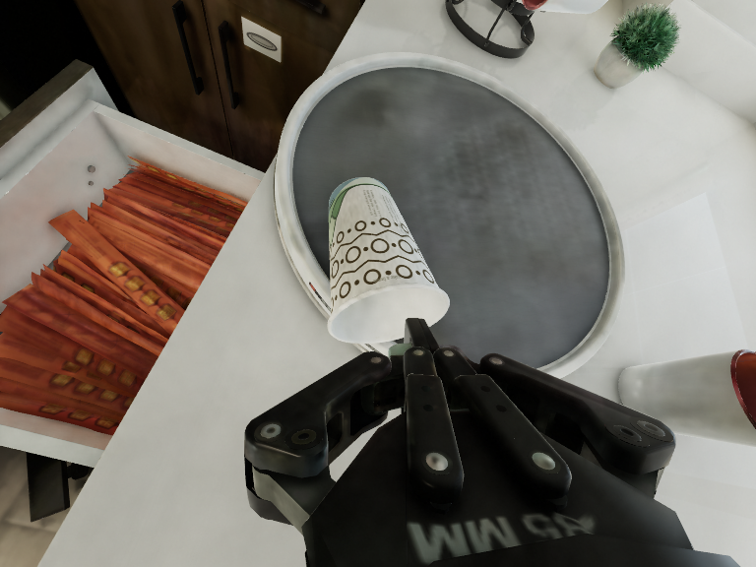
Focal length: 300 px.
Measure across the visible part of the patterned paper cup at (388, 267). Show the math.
Real span ≈ 12.5 cm
Edge pixels: (387, 341), (390, 194)
Apparent span = sqrt((390 - 387)^2 + (341 - 194)^2) = 147 px
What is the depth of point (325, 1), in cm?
60.5
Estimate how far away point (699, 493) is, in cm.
34.7
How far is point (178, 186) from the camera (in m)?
0.423
